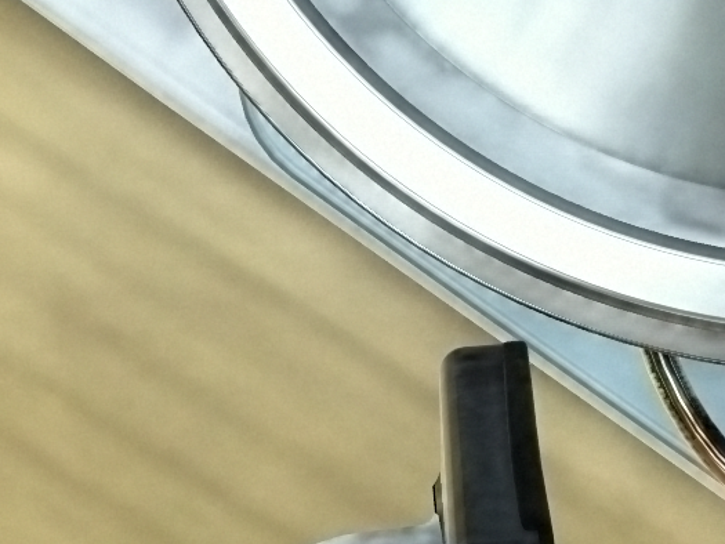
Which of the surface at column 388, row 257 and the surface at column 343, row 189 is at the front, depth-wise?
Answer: Should be the surface at column 343, row 189.
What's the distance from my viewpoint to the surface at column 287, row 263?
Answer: About 24.2 centimeters.
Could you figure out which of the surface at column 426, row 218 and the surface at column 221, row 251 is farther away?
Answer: That's the surface at column 221, row 251.
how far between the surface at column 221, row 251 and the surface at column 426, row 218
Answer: About 8.7 centimeters.
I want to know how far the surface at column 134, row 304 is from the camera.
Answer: 24.3 centimeters or so.
